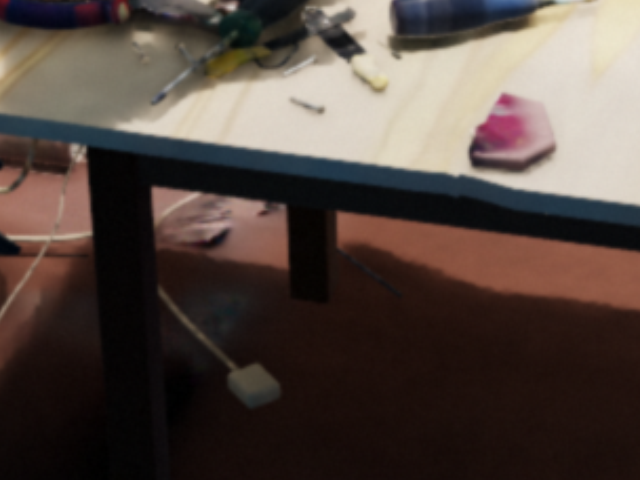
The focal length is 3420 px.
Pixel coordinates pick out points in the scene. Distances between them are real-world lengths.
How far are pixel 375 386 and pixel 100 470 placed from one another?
0.875 ft

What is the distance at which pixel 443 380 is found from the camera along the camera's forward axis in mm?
3067

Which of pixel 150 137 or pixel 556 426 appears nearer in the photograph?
pixel 150 137

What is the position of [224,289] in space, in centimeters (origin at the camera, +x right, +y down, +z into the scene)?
(-9.0, 4.6, 319.7)

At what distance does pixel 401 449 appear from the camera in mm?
2982

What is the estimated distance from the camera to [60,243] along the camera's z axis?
10.731 feet

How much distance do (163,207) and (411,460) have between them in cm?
47.5

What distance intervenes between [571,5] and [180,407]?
627 millimetres

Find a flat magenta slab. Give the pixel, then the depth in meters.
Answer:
(502, 137), 2.433 meters

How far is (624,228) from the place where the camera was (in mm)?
2458

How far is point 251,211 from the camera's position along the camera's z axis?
3308mm

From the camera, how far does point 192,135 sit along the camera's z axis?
8.102 feet

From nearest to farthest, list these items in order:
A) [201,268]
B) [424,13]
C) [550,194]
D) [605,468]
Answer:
1. [550,194]
2. [424,13]
3. [605,468]
4. [201,268]

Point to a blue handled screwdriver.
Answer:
[468, 11]

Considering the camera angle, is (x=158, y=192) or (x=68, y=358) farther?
(x=158, y=192)

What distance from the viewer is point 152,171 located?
2.550 m

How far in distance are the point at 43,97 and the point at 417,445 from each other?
0.618 m

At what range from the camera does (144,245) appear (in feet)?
8.511

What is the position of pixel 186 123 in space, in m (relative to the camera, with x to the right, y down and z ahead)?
(-0.097, -0.085, 2.484)
